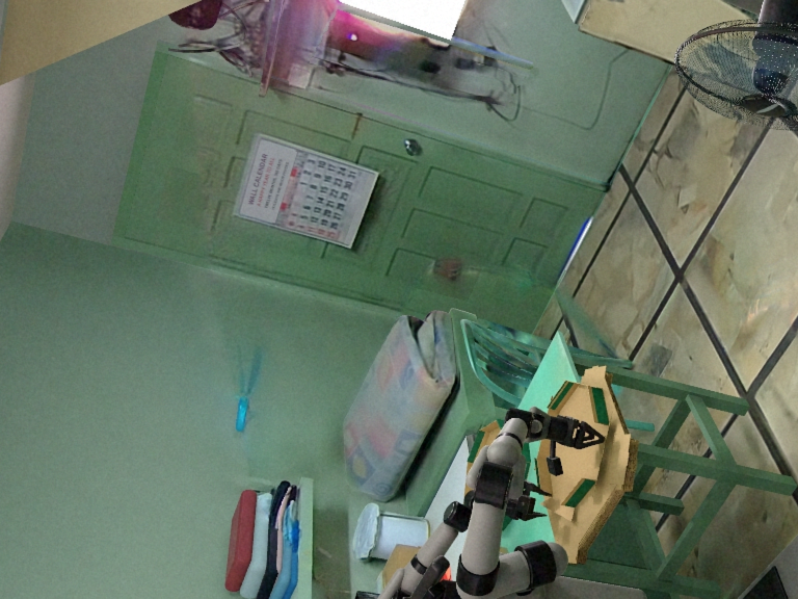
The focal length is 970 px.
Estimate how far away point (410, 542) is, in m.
3.471
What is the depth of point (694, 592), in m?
3.029
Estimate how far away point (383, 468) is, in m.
3.667
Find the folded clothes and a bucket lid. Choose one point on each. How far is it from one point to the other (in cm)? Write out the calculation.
Folded clothes: at (274, 567), depth ≈ 308.4 cm
Bucket lid: at (366, 544), depth ≈ 340.7 cm
Difference across the image ≈ 24.7 cm
Depth difference = 340.7 - 308.4 = 32.3 cm
Straight-line distance = √(difference across the image² + depth difference²) = √(24.7² + 32.3²) = 40.7 cm
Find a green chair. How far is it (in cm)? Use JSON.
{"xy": [509, 396], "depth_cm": 352.6}
